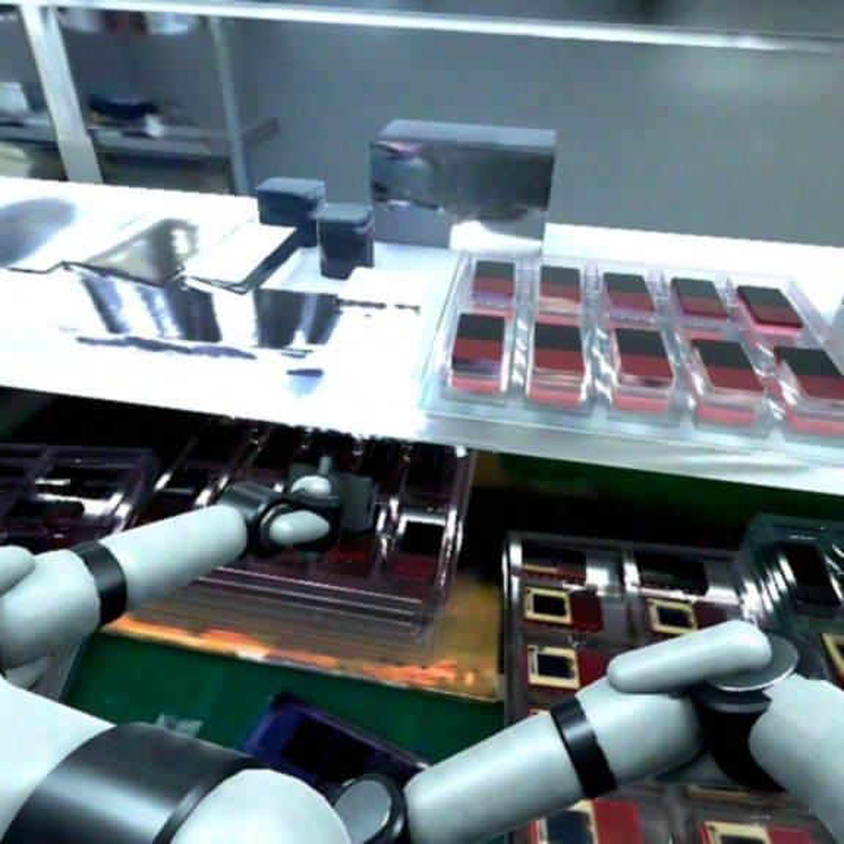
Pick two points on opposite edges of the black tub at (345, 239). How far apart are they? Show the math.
Real size ≈ 7.8 cm
Edge pixels: (318, 241), (373, 240)
Size in pixels = √((373 − 318)² + (241 − 240)²) = 55 px
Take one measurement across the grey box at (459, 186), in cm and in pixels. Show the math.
Real size ≈ 27.3 cm
Edge pixels: (369, 180), (550, 193)
Size in pixels = √((550 − 369)² + (193 − 180)²) = 181 px
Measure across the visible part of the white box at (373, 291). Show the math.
Real size ≈ 11.2 cm
Edge pixels: (341, 289), (430, 297)
Size in pixels = √((430 − 341)² + (297 − 289)²) = 89 px
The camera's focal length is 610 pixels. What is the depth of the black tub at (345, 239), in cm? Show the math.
Distance = focal length × real size ÷ size in pixels = 610 × 7.8 ÷ 55 = 86.5 cm
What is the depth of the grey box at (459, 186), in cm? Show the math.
Distance = focal length × real size ÷ size in pixels = 610 × 27.3 ÷ 181 = 92.0 cm
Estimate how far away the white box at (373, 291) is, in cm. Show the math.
Distance = focal length × real size ÷ size in pixels = 610 × 11.2 ÷ 89 = 76.8 cm
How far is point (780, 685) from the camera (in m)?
0.370
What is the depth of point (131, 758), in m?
0.222
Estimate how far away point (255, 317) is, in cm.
69.6
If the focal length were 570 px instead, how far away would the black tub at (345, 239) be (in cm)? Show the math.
Distance = focal length × real size ÷ size in pixels = 570 × 7.8 ÷ 55 = 80.8 cm
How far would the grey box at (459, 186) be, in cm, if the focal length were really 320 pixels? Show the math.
Distance = focal length × real size ÷ size in pixels = 320 × 27.3 ÷ 181 = 48.3 cm
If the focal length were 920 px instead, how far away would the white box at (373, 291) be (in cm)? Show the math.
Distance = focal length × real size ÷ size in pixels = 920 × 11.2 ÷ 89 = 115.8 cm
